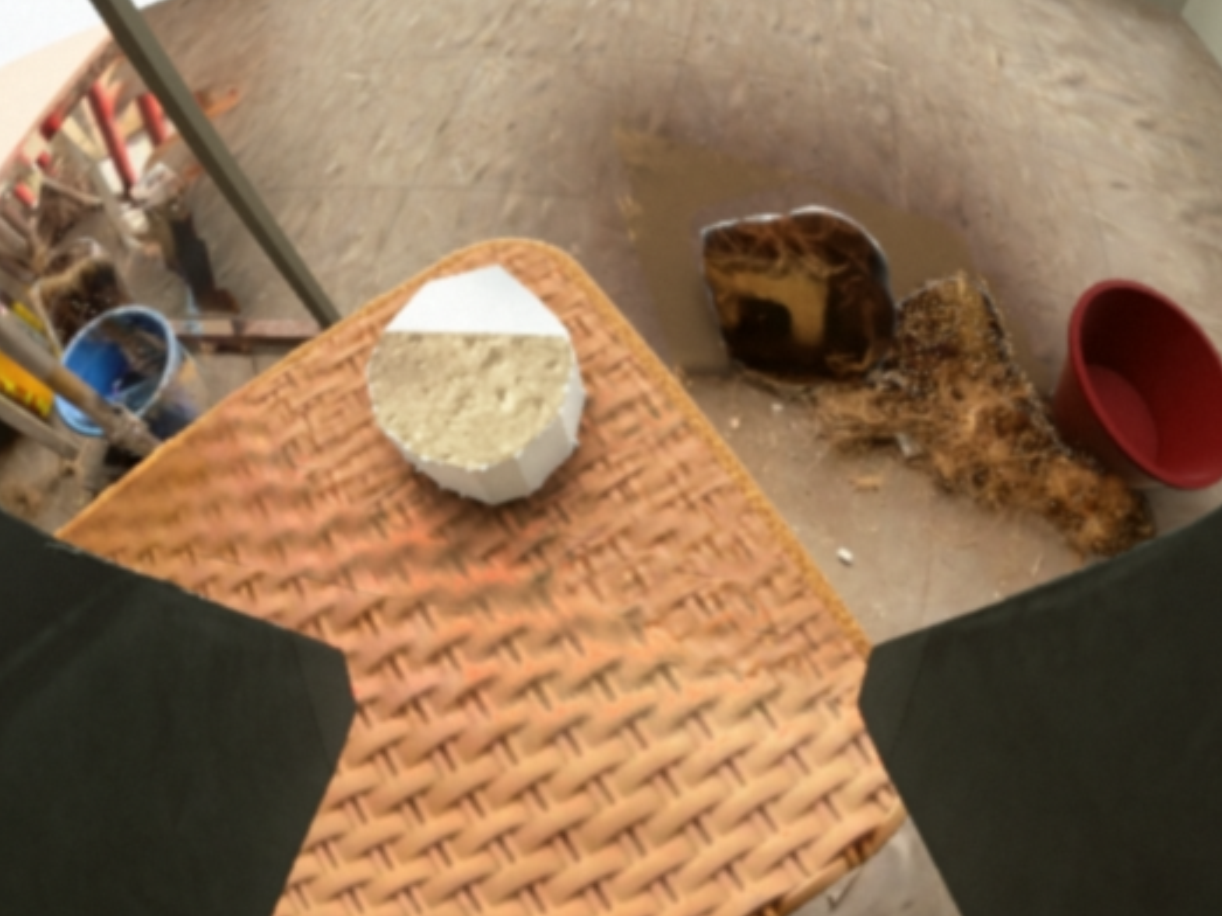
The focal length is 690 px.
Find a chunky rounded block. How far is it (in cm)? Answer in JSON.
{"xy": [466, 421], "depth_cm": 20.2}
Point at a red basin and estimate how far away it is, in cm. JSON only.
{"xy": [1181, 431], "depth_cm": 73.4}
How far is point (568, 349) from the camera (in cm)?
20.7
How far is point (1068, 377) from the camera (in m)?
0.726
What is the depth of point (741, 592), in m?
0.209
